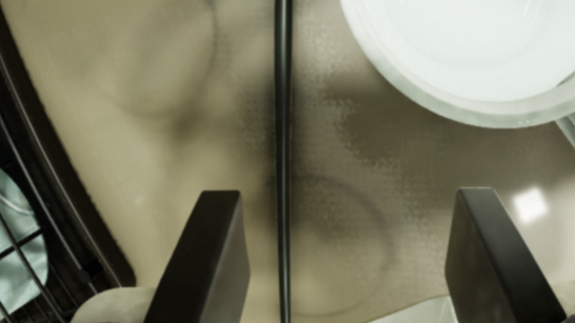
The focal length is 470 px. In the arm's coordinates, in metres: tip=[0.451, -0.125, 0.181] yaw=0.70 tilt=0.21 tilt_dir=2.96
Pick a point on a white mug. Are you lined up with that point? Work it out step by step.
White mug: pixel (508, 4)
Spot straight below the gripper: (375, 119)
Offset right in the picture ≈ 0.041 m
Offset up in the picture ≈ 0.046 m
Picture right, in the arm's axes = (cos(yaw), sin(yaw)) = (cos(0.70), sin(0.70)) = (0.765, 0.644)
Picture up, in the arm's axes = (-sin(yaw), cos(yaw)) = (-0.644, 0.765)
Move = offset right × picture right + offset up × picture up = 0.041 × (0.765, 0.644) + 0.046 × (-0.644, 0.765) = (0.002, 0.062) m
Target = tip + move = (0.451, -0.125) + (0.002, 0.062) = (0.453, -0.063) m
Distance to move = √(0.002² + 0.062²) = 0.062 m
Lined up (within 0.02 m)? 0.062 ≥ 0.02, so no
